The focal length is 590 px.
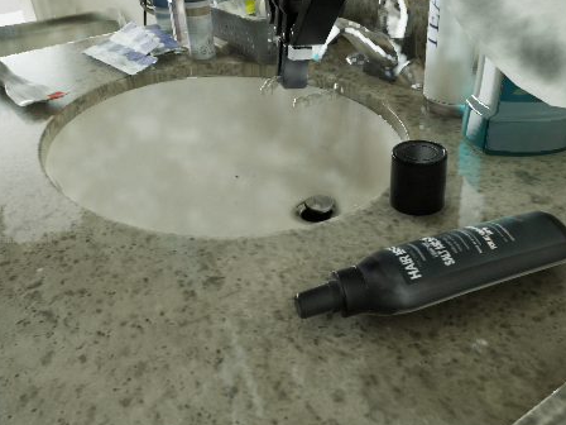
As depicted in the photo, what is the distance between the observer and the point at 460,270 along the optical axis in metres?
0.344

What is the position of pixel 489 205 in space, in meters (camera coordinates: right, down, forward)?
(0.158, -0.005, 0.454)

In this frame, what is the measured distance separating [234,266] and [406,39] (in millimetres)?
393

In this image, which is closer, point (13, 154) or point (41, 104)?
point (13, 154)

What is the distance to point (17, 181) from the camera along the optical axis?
533 millimetres

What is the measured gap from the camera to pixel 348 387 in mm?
313

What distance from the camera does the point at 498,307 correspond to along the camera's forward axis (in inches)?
14.09

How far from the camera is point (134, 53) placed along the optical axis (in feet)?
2.626

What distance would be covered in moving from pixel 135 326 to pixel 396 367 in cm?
15.8

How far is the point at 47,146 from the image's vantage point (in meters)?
0.624

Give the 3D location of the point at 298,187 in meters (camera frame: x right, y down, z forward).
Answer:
(0.021, -0.033, 0.784)

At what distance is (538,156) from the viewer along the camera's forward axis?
1.688ft

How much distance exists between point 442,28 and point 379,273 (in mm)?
307

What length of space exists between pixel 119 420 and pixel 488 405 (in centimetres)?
18.8

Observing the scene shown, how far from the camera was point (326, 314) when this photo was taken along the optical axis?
36.2 centimetres

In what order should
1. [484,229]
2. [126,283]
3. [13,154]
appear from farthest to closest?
[13,154] > [126,283] > [484,229]

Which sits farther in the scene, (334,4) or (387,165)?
(387,165)

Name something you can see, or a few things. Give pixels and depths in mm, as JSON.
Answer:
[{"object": "black small cap", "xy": [407, 177], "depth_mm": 432}, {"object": "chrome faucet", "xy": [377, 60], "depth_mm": 678}, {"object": "toothpaste tube", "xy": [3, 79], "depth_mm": 721}]
